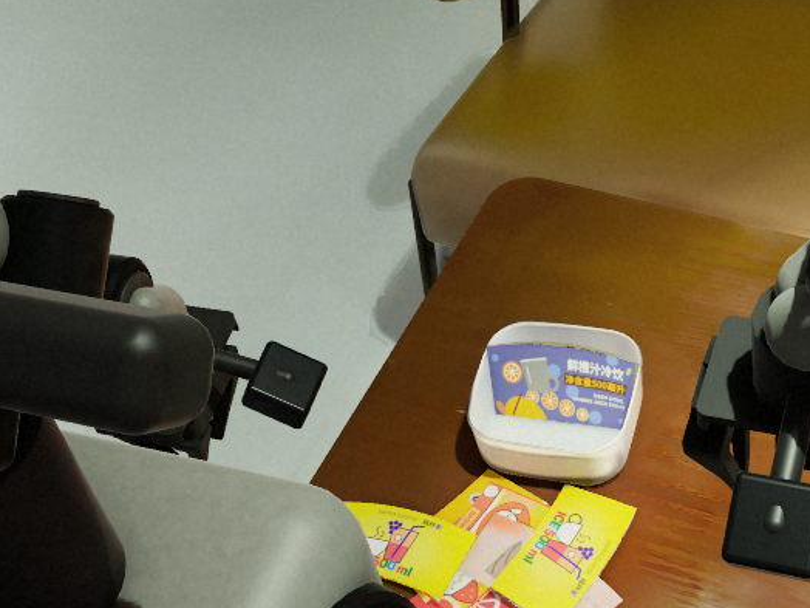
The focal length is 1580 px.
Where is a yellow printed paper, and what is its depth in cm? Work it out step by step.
Position in the image: (581, 548)
Edge pixels: (536, 528), (599, 574)
Size in pixels = √((599 − 536)² + (574 − 528)²) = 78 px
True size ≈ 6.0 cm
Distance = focal length × true size ÷ size in pixels = 1580 × 6.0 ÷ 78 = 121.5 cm
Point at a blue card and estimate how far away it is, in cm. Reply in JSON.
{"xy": [571, 389], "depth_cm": 124.6}
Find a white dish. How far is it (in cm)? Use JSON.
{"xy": [558, 446], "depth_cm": 124.7}
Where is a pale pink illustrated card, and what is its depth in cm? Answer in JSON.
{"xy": [489, 554], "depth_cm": 118.4}
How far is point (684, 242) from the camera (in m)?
1.37
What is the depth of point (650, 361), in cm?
129.2
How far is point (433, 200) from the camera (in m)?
1.80
